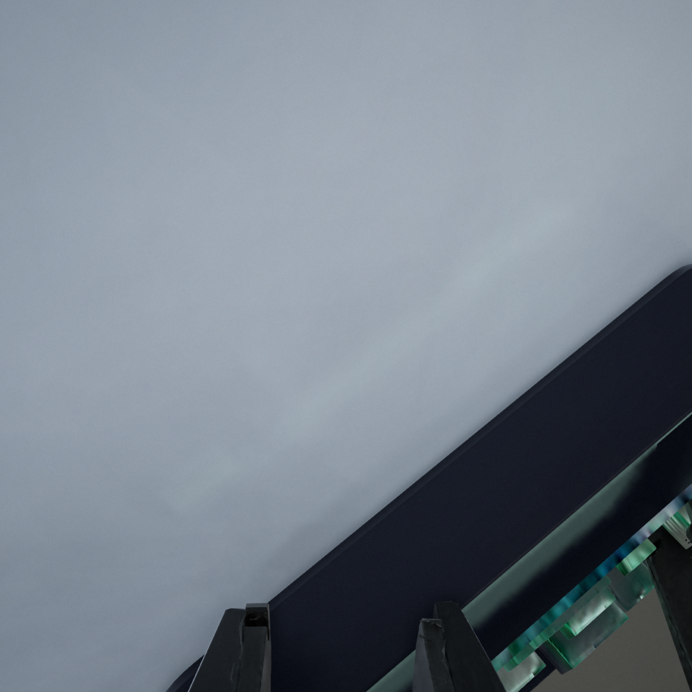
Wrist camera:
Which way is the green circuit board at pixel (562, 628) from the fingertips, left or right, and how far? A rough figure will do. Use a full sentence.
The side-to-side move that centers the gripper on the green circuit board at pixel (562, 628) is 5 centimeters right.
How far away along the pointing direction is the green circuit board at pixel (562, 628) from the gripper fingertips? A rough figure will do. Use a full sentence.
The approach-axis offset between the TCP and the green circuit board at pixel (562, 628) is 5 centimeters.
